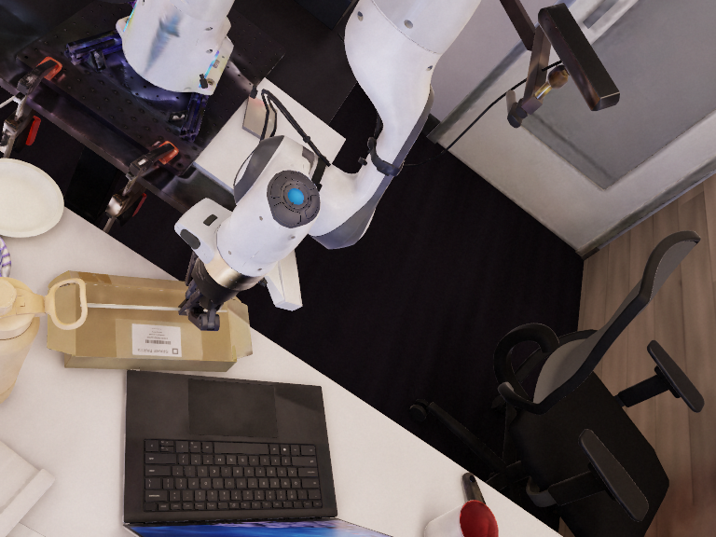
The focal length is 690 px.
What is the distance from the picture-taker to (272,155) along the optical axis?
2.817 feet

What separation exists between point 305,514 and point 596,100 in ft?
2.47

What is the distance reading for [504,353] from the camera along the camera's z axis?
2.04 m

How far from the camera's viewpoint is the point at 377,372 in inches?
91.91

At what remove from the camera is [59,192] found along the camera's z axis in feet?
3.75

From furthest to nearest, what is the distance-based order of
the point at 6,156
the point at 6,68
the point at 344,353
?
the point at 344,353, the point at 6,156, the point at 6,68

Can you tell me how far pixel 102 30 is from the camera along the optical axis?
1.18 meters

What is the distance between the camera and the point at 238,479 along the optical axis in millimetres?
1062

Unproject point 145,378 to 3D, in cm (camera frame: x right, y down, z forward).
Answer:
(-32.7, 16.9, 106.6)

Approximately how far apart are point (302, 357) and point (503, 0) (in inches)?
50.80

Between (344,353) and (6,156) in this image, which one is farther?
(344,353)

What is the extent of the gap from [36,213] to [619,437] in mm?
1710

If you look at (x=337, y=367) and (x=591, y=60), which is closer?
(x=591, y=60)

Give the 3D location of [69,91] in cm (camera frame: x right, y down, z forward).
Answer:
(-45.1, -27.6, 107.9)

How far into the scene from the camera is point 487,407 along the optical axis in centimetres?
253.3

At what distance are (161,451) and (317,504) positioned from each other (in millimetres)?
266

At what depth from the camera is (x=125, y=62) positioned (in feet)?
3.85

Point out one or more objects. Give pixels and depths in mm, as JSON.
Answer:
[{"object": "chair", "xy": [589, 491], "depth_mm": 1713}]
